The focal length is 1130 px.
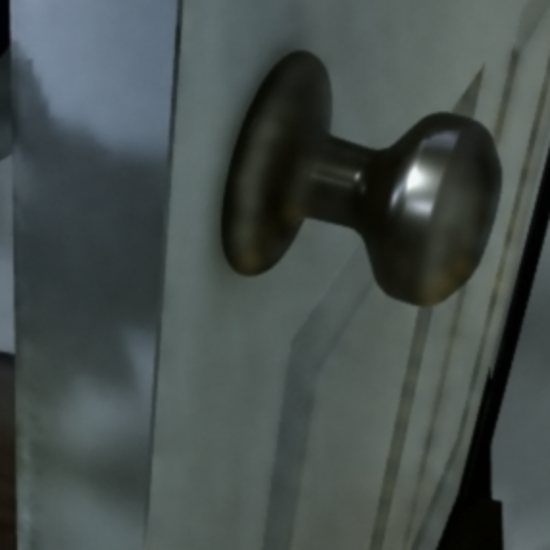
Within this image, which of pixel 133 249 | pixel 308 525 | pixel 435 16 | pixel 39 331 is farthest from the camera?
pixel 308 525

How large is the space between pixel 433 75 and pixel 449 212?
0.798 feet

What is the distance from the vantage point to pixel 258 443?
40.1 centimetres

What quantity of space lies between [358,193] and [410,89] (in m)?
0.184

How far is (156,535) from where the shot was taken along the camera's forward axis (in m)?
0.322

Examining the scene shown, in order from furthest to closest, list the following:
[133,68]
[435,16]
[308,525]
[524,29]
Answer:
[524,29] → [308,525] → [435,16] → [133,68]

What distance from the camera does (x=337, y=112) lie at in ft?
1.209

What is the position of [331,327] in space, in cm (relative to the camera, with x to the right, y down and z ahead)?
(2.4, 2.2, 48.1)

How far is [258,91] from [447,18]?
0.234 meters

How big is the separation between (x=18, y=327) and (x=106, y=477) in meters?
0.049

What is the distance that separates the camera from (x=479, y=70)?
2.104ft

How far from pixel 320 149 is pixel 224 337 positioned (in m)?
0.063

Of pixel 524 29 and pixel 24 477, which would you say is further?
pixel 524 29

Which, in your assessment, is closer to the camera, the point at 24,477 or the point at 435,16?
the point at 24,477

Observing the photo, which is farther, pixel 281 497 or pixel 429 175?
pixel 281 497

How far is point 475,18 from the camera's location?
0.566 m

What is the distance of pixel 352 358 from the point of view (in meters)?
0.529

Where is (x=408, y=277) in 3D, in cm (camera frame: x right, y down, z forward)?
(3.4, 0.1, 28.5)

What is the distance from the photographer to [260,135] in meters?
0.282

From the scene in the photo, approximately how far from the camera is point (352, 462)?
2.028ft

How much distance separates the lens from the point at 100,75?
0.807 ft

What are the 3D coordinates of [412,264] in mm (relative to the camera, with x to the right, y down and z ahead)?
(34, -3, 282)

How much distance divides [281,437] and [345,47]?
0.591 feet
